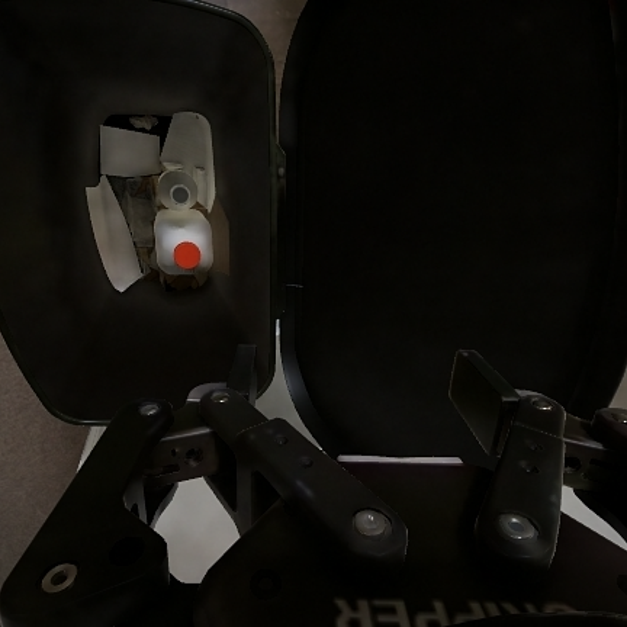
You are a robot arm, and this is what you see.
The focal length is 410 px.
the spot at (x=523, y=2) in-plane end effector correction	9 cm right; 15 cm up
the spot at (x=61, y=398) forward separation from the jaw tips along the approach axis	22 cm
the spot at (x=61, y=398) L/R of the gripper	left
